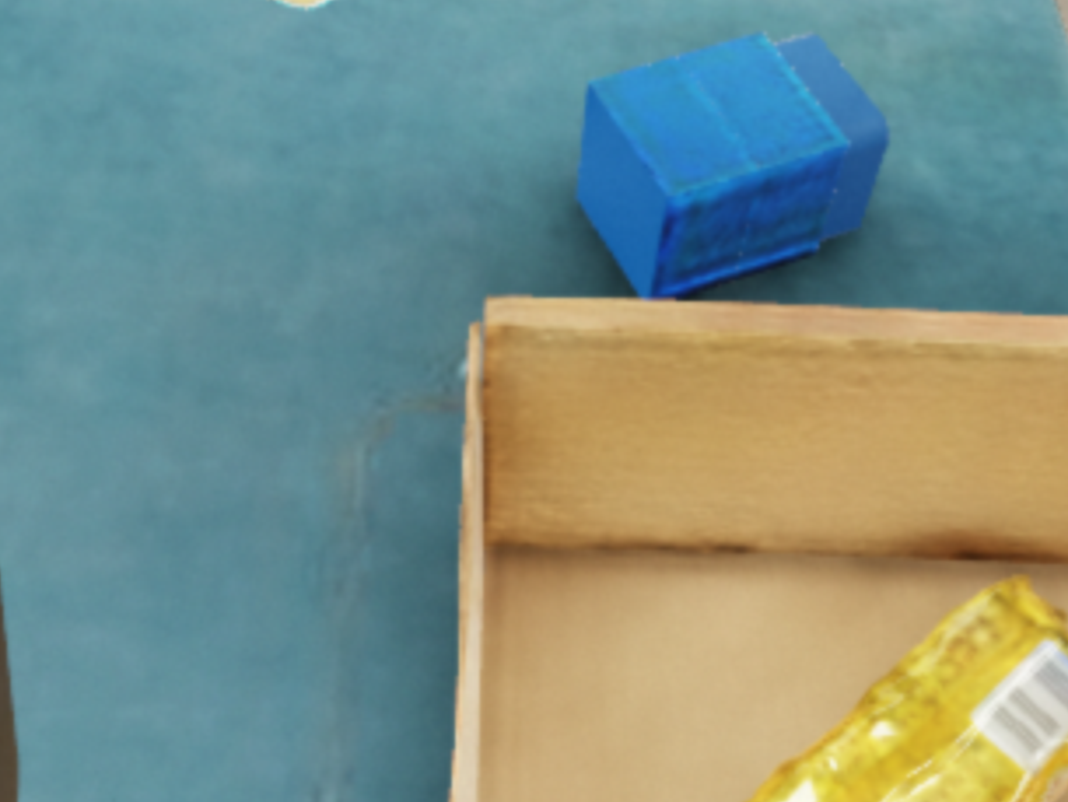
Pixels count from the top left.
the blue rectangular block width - 119 millimetres
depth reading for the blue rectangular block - 484 millimetres
